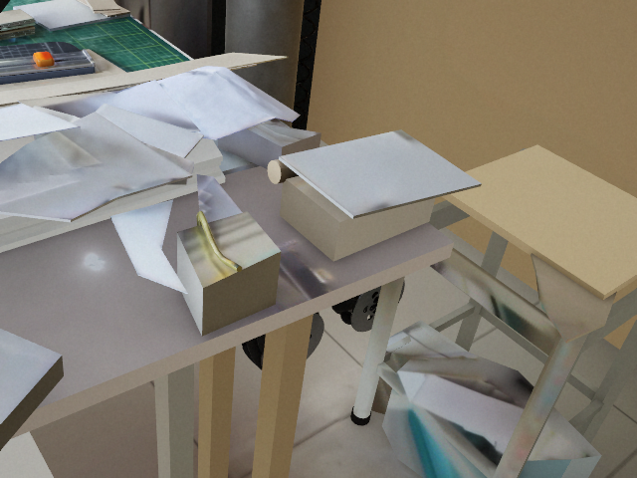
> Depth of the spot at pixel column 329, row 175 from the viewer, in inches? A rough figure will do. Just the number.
23
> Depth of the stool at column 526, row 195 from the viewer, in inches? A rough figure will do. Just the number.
45
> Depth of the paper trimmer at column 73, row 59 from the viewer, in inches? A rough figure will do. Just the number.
33
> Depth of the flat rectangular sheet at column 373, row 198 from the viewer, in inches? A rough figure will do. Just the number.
23
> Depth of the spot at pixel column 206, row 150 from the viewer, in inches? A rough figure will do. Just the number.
26
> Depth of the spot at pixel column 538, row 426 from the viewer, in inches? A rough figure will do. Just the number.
42
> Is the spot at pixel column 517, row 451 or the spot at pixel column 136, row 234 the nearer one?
spot at pixel column 136, row 234
